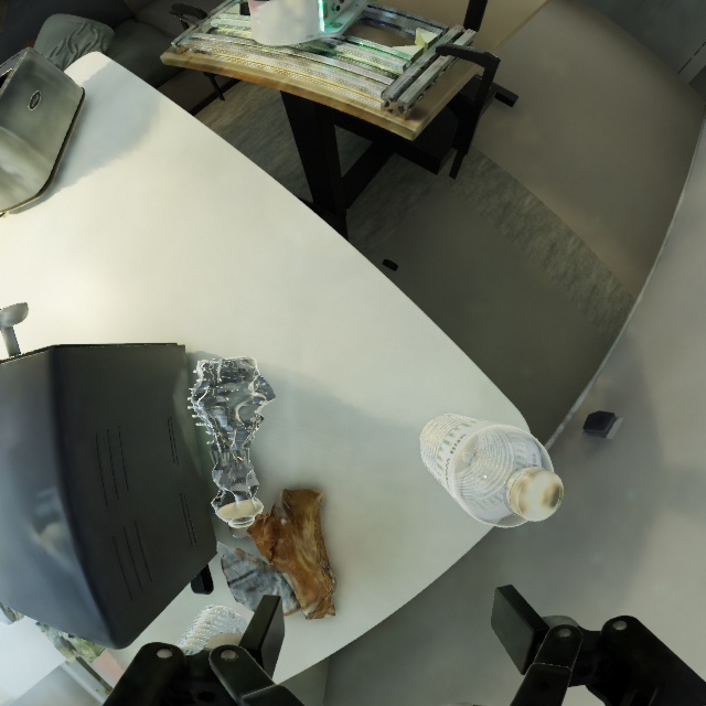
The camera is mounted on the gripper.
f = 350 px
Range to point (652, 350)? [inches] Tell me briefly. The camera is separated from point (652, 350) by 32.5 inches.
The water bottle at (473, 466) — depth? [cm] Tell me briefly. The depth of the water bottle at (473, 466) is 18.2 centimetres.
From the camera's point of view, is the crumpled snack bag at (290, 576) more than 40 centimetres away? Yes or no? no
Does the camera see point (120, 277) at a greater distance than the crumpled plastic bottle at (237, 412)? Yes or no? yes
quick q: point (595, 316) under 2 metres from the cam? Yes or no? yes
